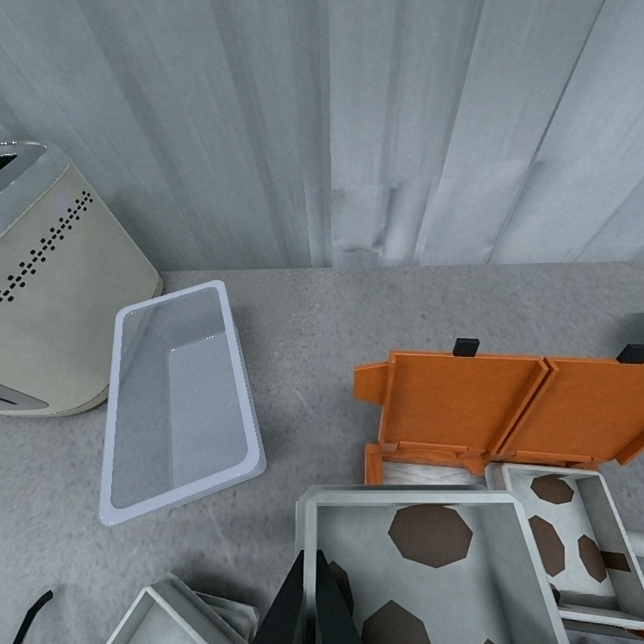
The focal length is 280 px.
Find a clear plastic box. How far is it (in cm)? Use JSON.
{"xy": [161, 447], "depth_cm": 24.8}
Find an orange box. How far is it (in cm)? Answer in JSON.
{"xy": [444, 434], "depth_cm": 18.2}
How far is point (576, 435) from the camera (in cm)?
16.8
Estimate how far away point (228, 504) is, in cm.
23.3
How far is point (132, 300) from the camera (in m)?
0.315
